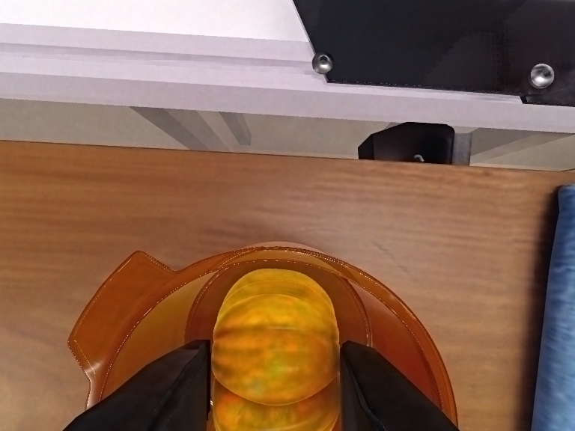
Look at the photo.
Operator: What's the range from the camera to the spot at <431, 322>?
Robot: around 93 millimetres
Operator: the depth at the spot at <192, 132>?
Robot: around 332 millimetres
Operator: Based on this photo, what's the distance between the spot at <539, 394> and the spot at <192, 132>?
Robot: around 392 millimetres
